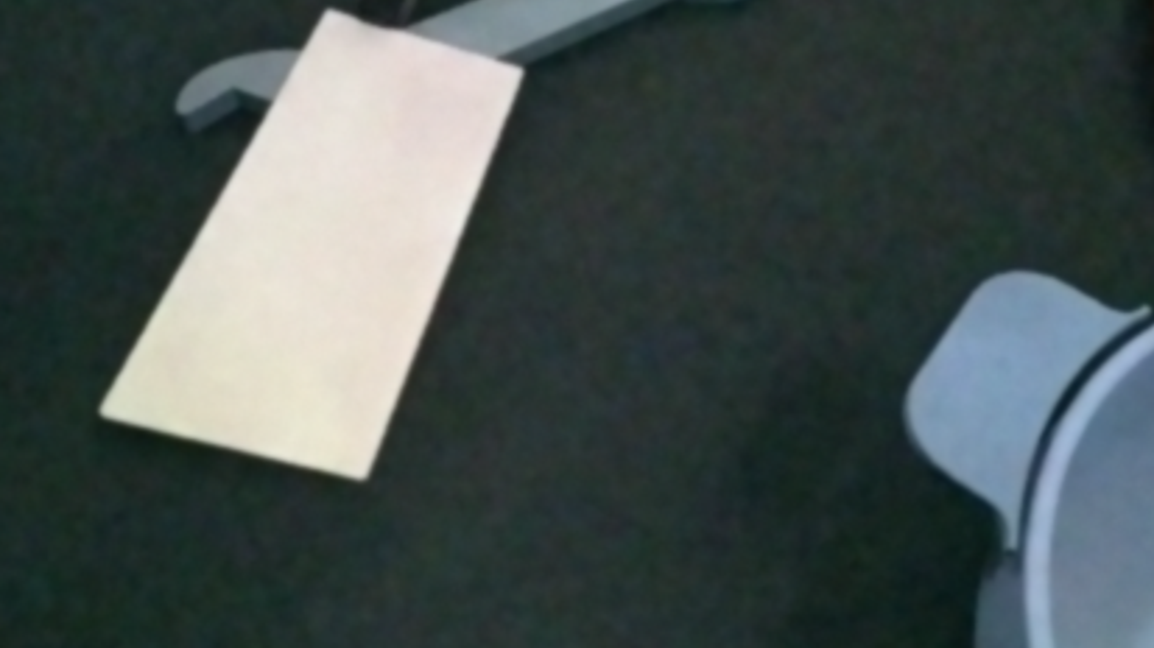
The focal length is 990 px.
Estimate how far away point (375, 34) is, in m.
0.237
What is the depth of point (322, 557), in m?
0.179
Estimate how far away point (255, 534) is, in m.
0.181
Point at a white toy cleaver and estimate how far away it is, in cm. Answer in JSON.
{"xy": [317, 350], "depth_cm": 19.7}
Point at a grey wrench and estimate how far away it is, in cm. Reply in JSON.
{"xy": [484, 29], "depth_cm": 24.7}
